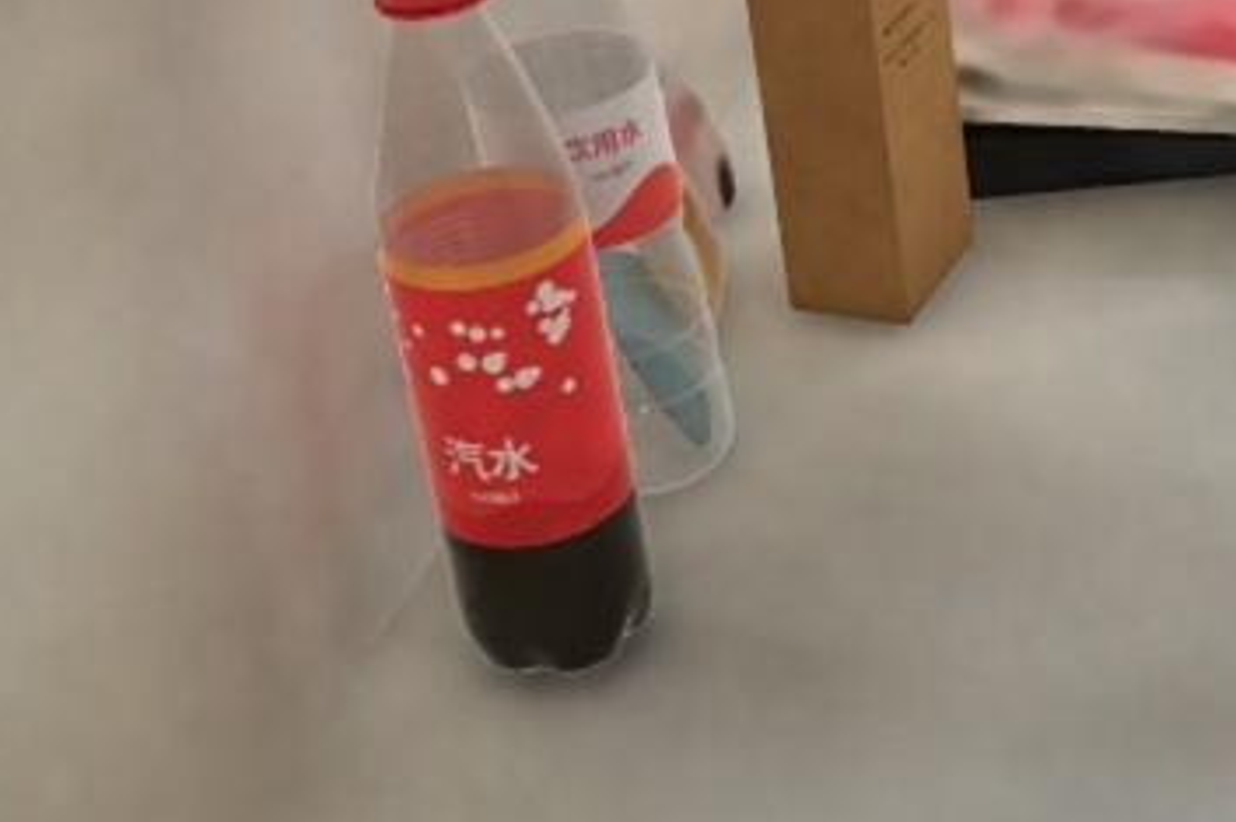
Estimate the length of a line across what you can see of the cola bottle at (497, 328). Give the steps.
Real size ≈ 5.8 cm
Edge pixels: (399, 349), (605, 307)
Apparent size = √((605 - 399)² + (349 - 307)²) = 210 px
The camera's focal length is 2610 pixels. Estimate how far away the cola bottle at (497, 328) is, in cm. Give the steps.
Depth = focal length · real size / apparent size = 2610 · 5.8 / 210 = 72.1 cm
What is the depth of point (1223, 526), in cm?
78.6
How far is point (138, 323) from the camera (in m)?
0.66
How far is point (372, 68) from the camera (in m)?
0.78
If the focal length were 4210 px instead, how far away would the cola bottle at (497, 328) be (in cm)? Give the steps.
Depth = focal length · real size / apparent size = 4210 · 5.8 / 210 = 116.3 cm
